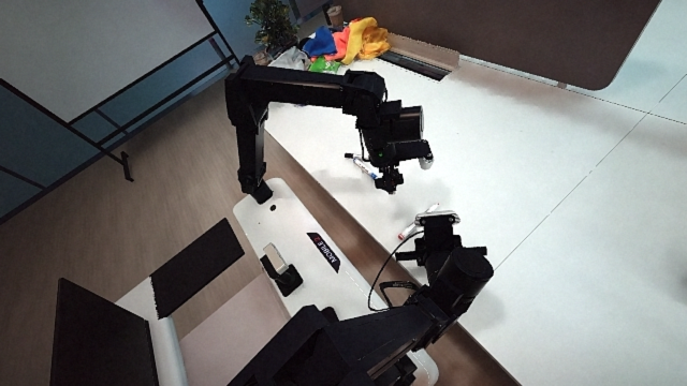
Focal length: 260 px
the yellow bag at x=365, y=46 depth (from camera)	111.3 cm
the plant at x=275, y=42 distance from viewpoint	113.0 cm
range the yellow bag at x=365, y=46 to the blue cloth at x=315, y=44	21.7 cm
